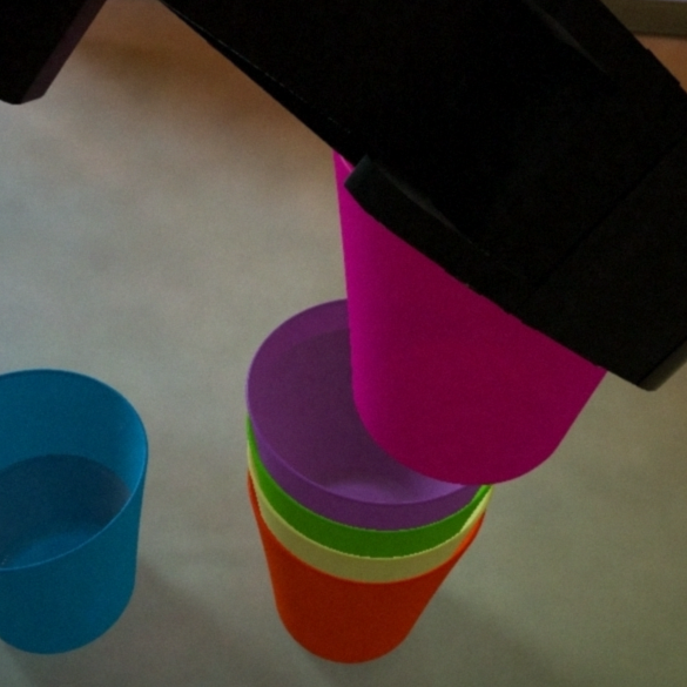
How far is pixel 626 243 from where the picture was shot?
3.48 inches

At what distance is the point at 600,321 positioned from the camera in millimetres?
96

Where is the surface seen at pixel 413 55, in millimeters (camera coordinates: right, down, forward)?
(6, -25, 75)

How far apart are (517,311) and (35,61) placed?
52 millimetres

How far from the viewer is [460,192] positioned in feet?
0.27

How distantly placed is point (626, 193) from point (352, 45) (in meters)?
0.03

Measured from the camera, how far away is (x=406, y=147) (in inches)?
3.18

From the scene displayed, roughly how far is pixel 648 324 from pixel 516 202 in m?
0.03

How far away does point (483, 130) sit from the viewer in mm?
84

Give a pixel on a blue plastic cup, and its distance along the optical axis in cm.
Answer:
[42, 470], 32.3 cm

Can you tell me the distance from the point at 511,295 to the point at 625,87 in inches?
0.89

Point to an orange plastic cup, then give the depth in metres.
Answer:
(350, 611), 0.276 metres

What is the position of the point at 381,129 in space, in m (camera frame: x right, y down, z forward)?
(0.003, -0.020, 0.078)

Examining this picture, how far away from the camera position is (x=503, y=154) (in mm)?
81

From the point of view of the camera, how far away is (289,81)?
72mm

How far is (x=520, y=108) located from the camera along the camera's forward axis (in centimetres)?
8.0
